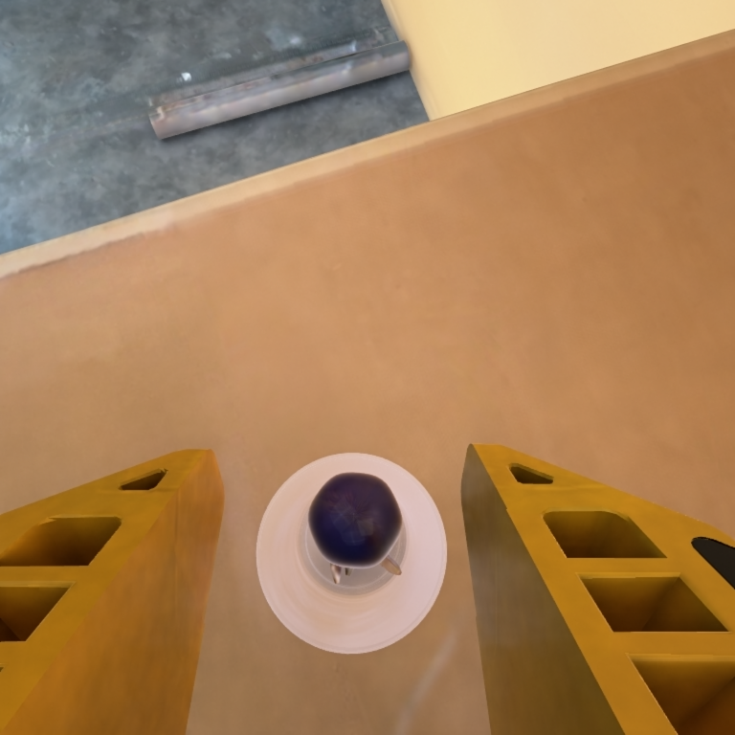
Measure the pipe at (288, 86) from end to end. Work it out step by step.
Real size: about 51.4 cm
Opposite edges: (152, 124), (409, 54)
Size in pixels = sqrt((409 - 152)^2 + (124 - 54)^2) = 266 px
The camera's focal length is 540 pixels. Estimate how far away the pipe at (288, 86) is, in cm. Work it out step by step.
Distance from the camera = focal length * real size / size in pixels = 540 * 51.4 / 266 = 104.3 cm
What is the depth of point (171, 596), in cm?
7.4
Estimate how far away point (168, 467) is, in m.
0.082
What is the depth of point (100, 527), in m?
0.071
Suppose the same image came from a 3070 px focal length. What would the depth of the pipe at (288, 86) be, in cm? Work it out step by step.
Distance from the camera = focal length * real size / size in pixels = 3070 * 51.4 / 266 = 593.2 cm
